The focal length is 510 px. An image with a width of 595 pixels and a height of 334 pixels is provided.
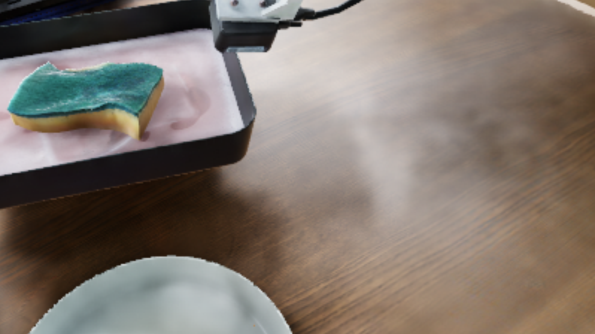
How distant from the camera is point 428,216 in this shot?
430 millimetres

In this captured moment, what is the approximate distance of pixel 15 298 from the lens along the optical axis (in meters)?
0.362

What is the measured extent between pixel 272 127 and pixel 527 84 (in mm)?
278

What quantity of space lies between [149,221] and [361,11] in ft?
1.305

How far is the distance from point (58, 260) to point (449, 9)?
542mm

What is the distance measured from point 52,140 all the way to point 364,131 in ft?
0.925

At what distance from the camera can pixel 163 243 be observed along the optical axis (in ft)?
1.312

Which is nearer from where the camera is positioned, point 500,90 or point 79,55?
point 79,55

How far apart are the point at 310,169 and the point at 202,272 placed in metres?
0.145

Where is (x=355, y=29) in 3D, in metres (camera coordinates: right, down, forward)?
(0.070, -0.169, 0.622)

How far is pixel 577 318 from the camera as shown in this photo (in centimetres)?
37.5

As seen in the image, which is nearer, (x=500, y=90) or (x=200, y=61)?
(x=200, y=61)

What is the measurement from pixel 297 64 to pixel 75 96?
0.836ft

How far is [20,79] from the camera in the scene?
436mm

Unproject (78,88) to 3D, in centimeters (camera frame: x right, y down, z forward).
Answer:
(-18.2, -6.5, 40.3)

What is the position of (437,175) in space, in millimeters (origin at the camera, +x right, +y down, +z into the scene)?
(123, 7, 462)

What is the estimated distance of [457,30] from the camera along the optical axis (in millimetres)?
624

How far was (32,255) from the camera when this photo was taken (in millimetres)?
387

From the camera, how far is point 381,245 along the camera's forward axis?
409mm

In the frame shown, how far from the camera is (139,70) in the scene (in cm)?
42.1
